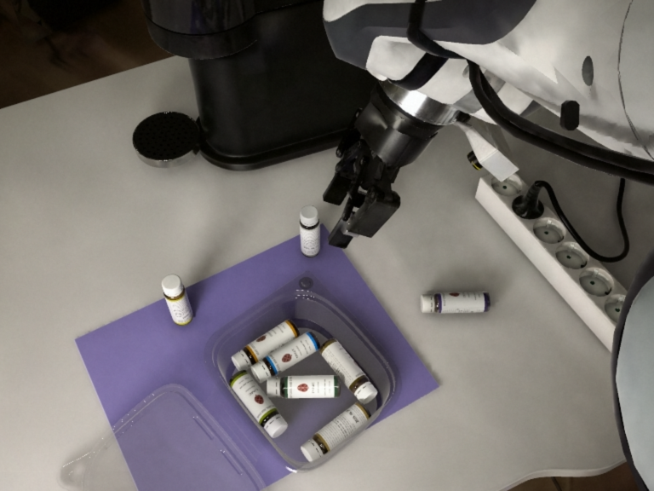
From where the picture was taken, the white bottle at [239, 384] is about 76 cm away.
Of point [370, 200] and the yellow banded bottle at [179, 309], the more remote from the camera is the yellow banded bottle at [179, 309].
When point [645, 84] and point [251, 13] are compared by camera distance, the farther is point [251, 13].
